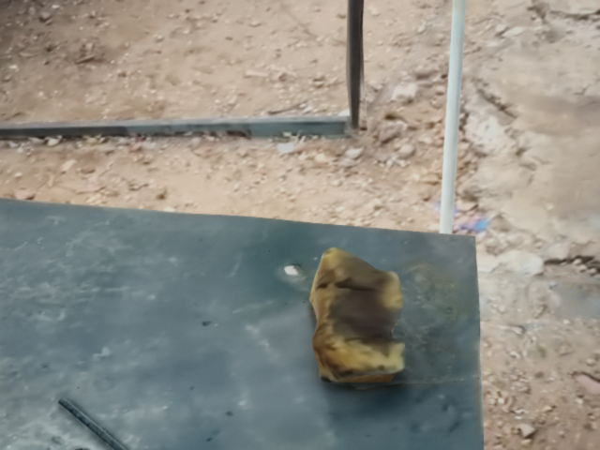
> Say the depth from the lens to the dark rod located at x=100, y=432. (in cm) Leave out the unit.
113.8
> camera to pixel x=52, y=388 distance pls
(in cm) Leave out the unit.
119.0
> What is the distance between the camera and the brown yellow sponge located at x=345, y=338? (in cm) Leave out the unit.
116.6
